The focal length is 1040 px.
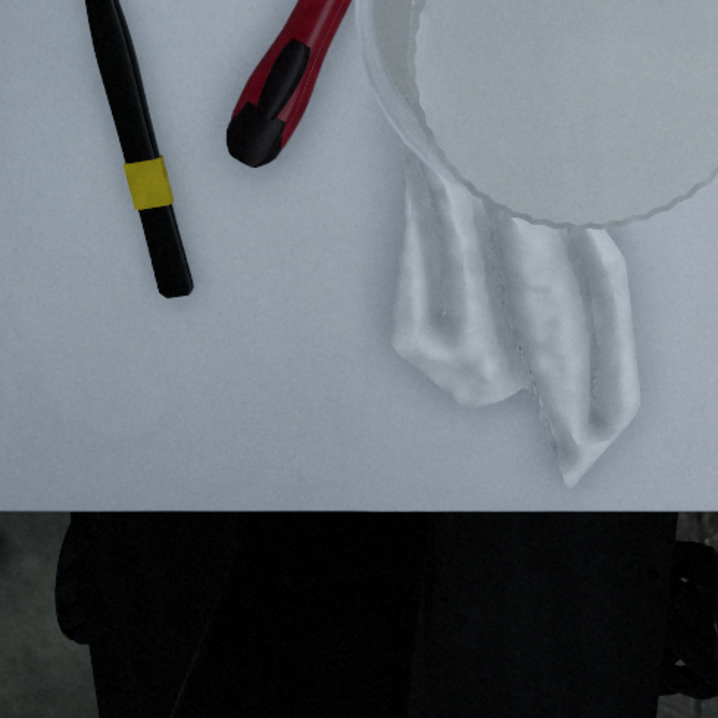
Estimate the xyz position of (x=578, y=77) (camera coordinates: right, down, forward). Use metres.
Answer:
(0.023, -0.029, 0.109)

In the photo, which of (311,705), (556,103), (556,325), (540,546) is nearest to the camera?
(556,103)

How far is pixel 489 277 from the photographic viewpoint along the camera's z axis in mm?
308

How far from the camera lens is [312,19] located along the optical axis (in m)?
0.281

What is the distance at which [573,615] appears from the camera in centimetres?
95.6

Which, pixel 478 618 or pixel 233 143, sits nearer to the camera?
pixel 233 143

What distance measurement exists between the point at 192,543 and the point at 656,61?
2.997 feet

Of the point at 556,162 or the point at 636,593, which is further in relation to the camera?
the point at 636,593

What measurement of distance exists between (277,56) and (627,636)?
79.2cm

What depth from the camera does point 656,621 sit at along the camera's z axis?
3.105ft

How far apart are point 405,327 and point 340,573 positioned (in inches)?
17.98

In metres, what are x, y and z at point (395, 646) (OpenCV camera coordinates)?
(0.022, 0.181, 0.673)

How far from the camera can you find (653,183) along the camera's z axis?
4.42 inches

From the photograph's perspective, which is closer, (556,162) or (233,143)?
(556,162)

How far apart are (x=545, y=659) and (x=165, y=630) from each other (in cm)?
36.1

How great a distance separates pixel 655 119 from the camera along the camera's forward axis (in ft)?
0.359

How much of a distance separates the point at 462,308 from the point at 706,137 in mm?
191

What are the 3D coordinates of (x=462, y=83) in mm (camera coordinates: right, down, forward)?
(11, -29, 110)

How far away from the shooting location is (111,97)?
30.3 cm

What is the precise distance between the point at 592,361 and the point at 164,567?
74.7 cm

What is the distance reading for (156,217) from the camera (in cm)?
31.8

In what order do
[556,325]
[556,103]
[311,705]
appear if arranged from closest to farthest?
[556,103] < [556,325] < [311,705]

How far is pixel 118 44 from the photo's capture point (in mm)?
296
